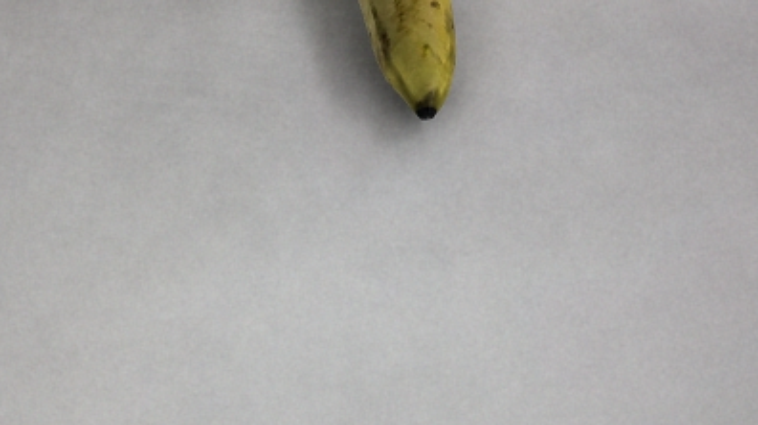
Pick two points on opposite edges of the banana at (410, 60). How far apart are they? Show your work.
True size ≈ 3.2 cm
Edges: (377, 60), (455, 60)
Size in the image = 455 − 377 = 78 px
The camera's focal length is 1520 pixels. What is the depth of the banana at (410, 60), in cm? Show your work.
Depth = focal length × true size ÷ size in the image = 1520 × 3.2 ÷ 78 = 62.4 cm
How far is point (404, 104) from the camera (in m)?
0.64
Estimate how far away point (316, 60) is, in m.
0.65
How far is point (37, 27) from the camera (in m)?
0.66
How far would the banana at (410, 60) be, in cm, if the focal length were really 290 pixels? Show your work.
Depth = focal length × true size ÷ size in the image = 290 × 3.2 ÷ 78 = 11.9 cm
